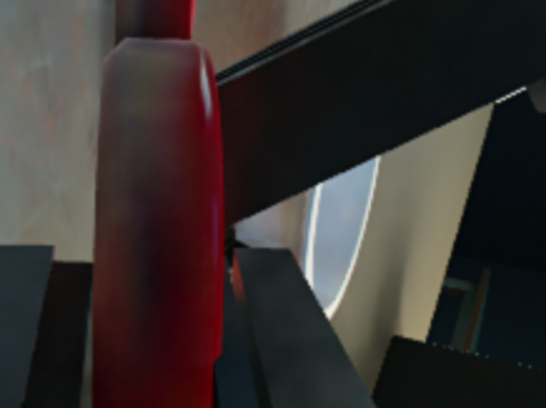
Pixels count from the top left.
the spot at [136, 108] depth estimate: 60 millimeters
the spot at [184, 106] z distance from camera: 60 millimeters
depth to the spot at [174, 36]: 96 millimeters
